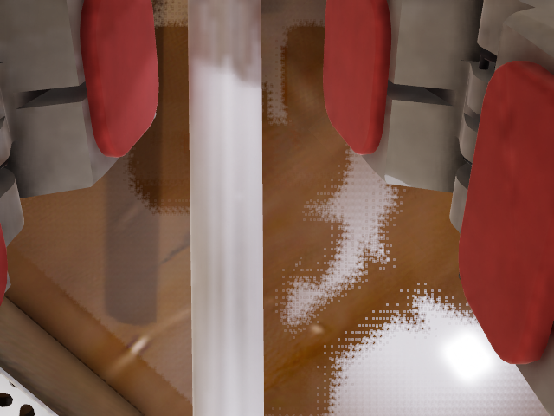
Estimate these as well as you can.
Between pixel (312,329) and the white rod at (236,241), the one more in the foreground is the white rod at (236,241).
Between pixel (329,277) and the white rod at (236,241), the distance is 0.091m.
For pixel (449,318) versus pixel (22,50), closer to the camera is pixel (22,50).
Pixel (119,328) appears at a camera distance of 0.217m.
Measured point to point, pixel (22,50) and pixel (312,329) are 0.150m apart.
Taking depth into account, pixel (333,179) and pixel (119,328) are 0.089m apart.
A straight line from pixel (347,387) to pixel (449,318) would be 0.044m long.
